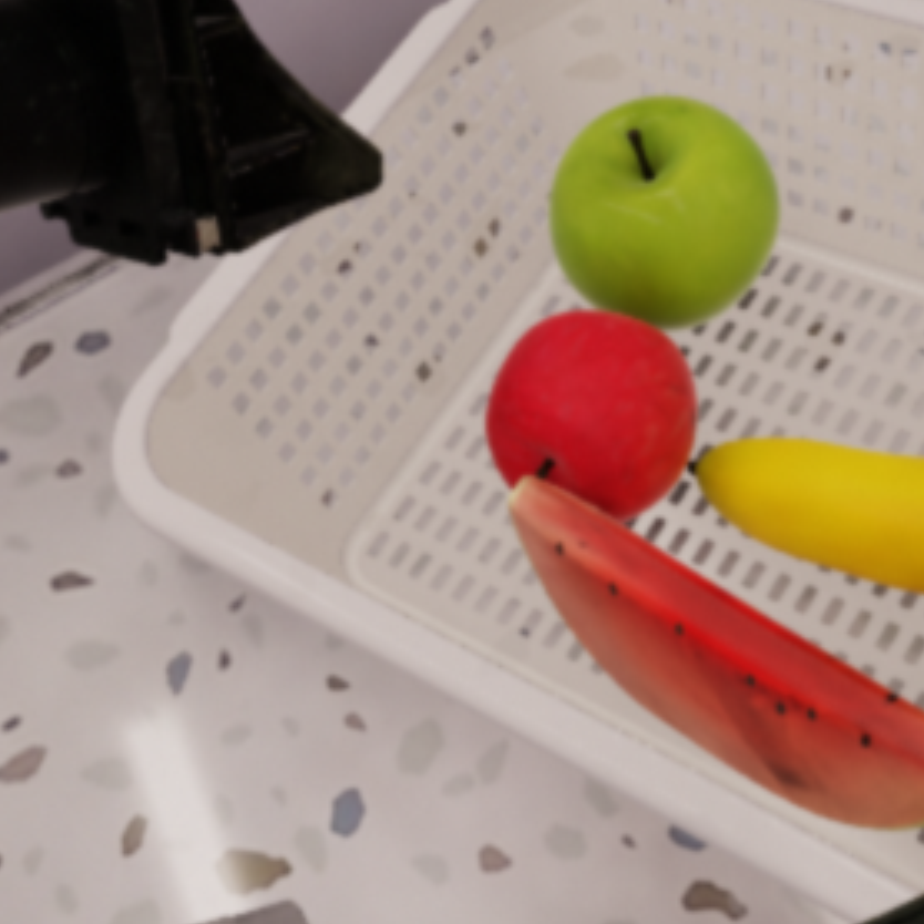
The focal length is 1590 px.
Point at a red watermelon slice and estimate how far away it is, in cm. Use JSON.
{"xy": [902, 756], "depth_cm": 40.7}
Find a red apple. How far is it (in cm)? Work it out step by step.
Location: (589, 370)
Endpoints: (495, 378), (694, 440)
Apparent size = sqrt((694 - 495)**2 + (440 - 378)**2) = 208 px
Physical size ~ 6.6 cm
Depth = focal length * physical size / apparent size = 1590 * 6.6 / 208 = 50.5 cm
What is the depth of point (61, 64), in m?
0.42
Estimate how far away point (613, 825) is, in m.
0.49
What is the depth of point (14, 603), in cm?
59.2
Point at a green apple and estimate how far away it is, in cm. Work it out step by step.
Location: (676, 171)
Endpoints: (555, 174), (774, 246)
Apparent size = sqrt((774 - 555)**2 + (246 - 174)**2) = 231 px
Physical size ~ 7.8 cm
Depth = focal length * physical size / apparent size = 1590 * 7.8 / 231 = 53.7 cm
